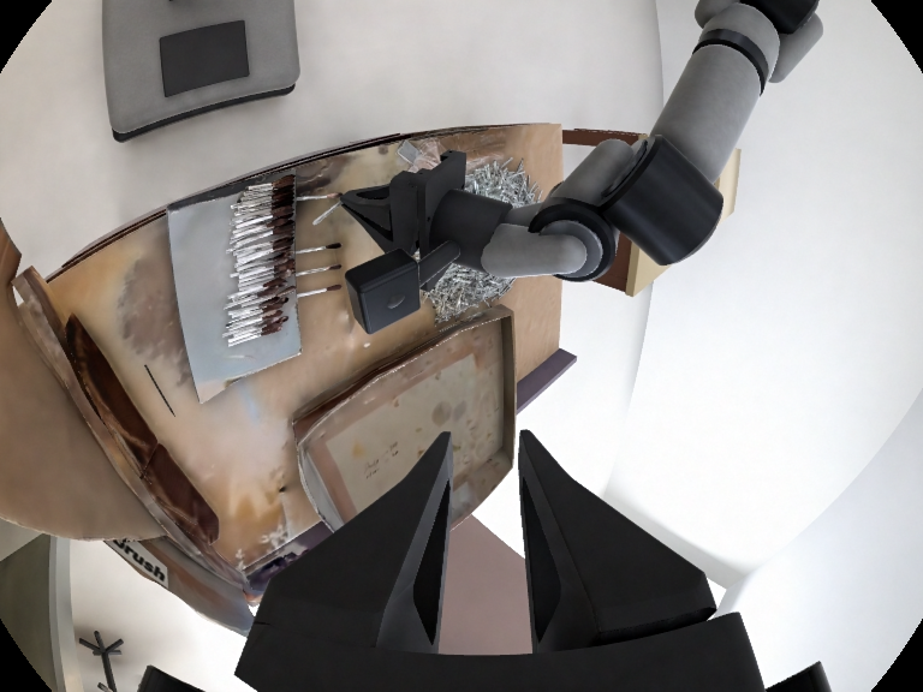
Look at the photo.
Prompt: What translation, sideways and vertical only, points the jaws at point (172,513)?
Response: 326 millimeters to the left and 214 millimeters down.

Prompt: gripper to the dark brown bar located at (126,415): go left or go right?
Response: Left, I think.

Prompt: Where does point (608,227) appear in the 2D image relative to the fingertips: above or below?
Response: In the 2D image, point (608,227) is above the fingertips.

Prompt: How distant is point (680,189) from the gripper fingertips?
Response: Point (680,189) is 162 millimeters away.

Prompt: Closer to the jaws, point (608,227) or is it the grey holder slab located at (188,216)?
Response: Point (608,227) is the nearer one.

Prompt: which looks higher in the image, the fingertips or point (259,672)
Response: The fingertips are higher in the image.

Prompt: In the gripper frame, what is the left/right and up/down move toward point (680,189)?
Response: The in-plane displacement from the gripper axis to point (680,189) amounts to 104 millimeters to the right and 80 millimeters up.

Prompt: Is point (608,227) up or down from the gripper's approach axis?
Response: For pointing at point (608,227), the required vertical shift in the gripper's frame is up.

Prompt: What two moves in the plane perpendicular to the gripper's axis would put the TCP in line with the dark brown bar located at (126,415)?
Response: The gripper should go 333 millimeters to the left and 93 millimeters down.

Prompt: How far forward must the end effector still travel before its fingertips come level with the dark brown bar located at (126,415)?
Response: About 87 millimeters.

